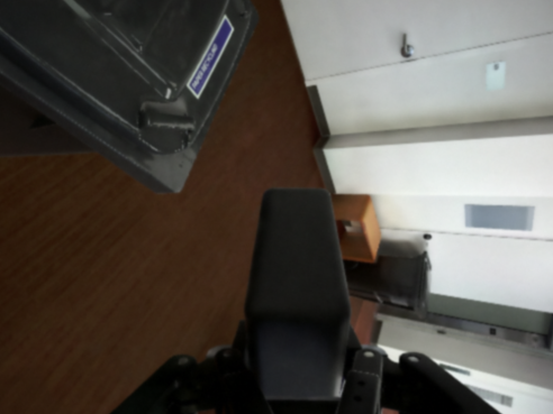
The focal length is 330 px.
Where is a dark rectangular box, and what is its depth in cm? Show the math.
Pixel: (287, 278)
Edges: (246, 292), (348, 292)
Size in the image = 348 - 246 = 102 px
Physical size ≈ 4.7 cm
Distance from the camera = focal length * physical size / size in the image = 330 * 4.7 / 102 = 15.2 cm
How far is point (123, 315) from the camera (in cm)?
154.5
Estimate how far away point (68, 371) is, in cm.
134.6
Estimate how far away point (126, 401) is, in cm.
11.6
